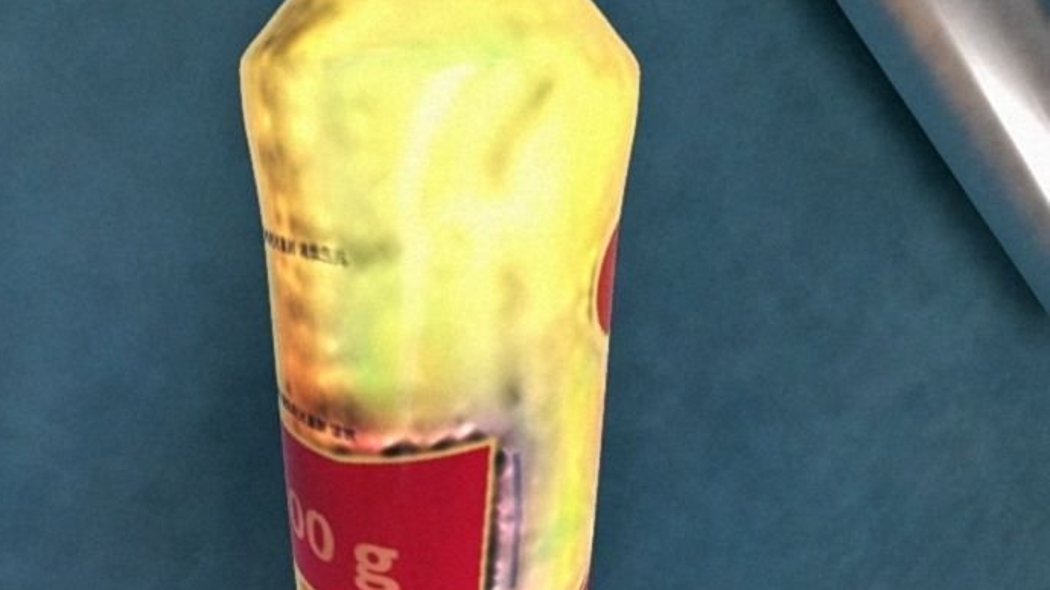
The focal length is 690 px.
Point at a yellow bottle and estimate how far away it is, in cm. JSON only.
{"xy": [519, 95], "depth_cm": 8.4}
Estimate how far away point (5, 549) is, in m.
0.154
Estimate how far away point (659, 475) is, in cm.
18.8
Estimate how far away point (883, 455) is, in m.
0.205
